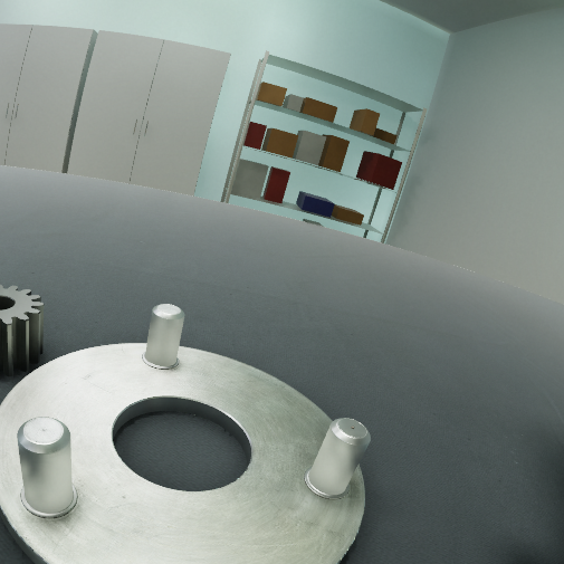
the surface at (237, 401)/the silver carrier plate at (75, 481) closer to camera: silver carrier plate at (75, 481)
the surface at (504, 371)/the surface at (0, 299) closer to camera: surface at (0, 299)
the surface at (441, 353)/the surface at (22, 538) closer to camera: surface at (22, 538)
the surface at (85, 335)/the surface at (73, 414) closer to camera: surface at (73, 414)
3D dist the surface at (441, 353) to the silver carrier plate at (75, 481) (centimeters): 29
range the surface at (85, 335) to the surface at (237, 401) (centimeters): 9
